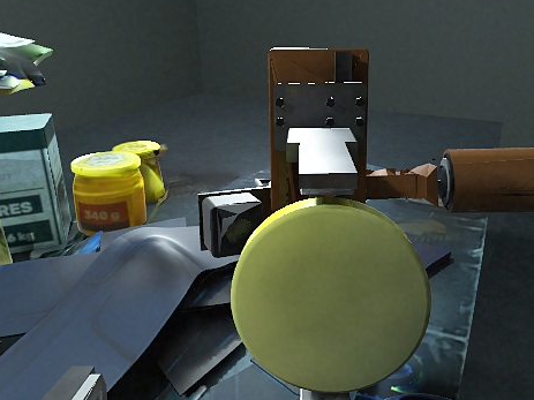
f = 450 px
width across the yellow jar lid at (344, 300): 5.8 centimetres
